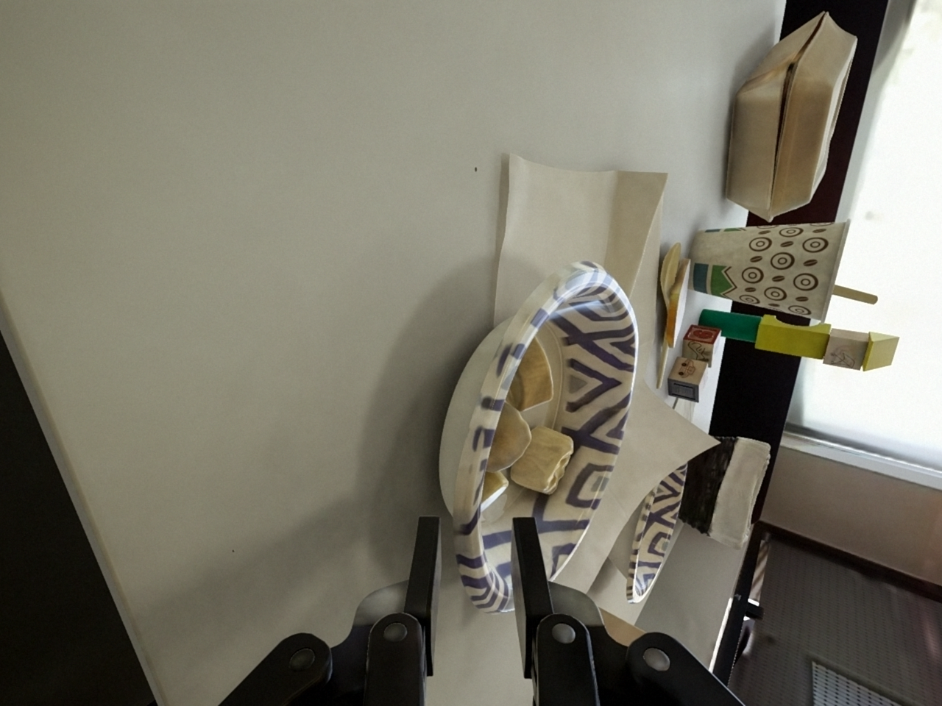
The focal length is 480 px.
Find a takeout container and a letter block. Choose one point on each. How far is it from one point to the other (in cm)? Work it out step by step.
Takeout container: pixel (782, 151), depth ≈ 45.2 cm
Letter block: pixel (691, 385), depth ≈ 47.6 cm
Gap in the image plane ≈ 23.4 cm
Depth gap = 47.6 - 45.2 = 2.4 cm
Total distance = sqrt(gap in the image plane^2 + depth gap^2) = sqrt(23.4^2 + 2.4^2) = 23.5 cm
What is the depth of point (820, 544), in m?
1.412
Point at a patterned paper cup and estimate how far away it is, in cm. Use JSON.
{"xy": [736, 270], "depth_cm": 42.4}
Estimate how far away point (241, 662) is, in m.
0.141
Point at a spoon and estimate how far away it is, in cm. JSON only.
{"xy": [672, 267], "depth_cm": 40.2}
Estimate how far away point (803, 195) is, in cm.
47.9
